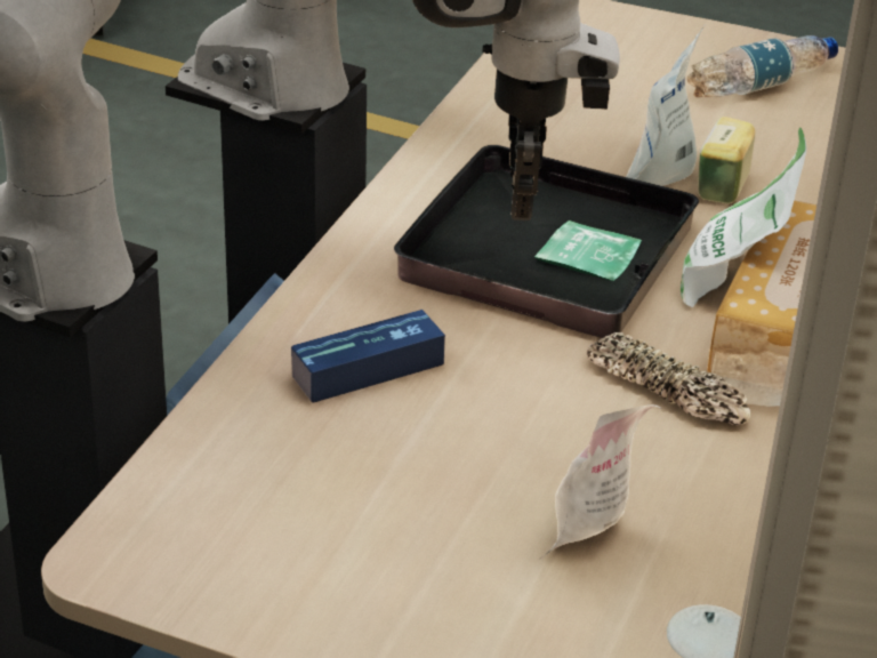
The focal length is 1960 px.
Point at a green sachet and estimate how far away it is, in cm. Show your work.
Pixel: (581, 256)
Edge pixels: (550, 238), (630, 261)
Apparent span = √((630 − 550)² + (261 − 238)²) = 83 px
True span ≈ 9.7 cm
Depth = focal length × true span ÷ apparent span = 1960 × 9.7 ÷ 83 = 229.1 cm
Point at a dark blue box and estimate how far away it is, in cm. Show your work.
Pixel: (388, 347)
Edge pixels: (292, 377), (444, 333)
Apparent span = √((444 − 292)² + (377 − 333)²) = 158 px
True span ≈ 16.5 cm
Depth = focal length × true span ÷ apparent span = 1960 × 16.5 ÷ 158 = 204.7 cm
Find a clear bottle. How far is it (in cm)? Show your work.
Pixel: (769, 57)
Edge pixels: (752, 43), (764, 88)
Apparent span = √((764 − 752)² + (88 − 43)²) = 47 px
True span ≈ 6.1 cm
Depth = focal length × true span ÷ apparent span = 1960 × 6.1 ÷ 47 = 254.4 cm
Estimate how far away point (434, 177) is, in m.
2.387
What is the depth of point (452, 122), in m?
2.498
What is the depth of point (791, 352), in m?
1.284
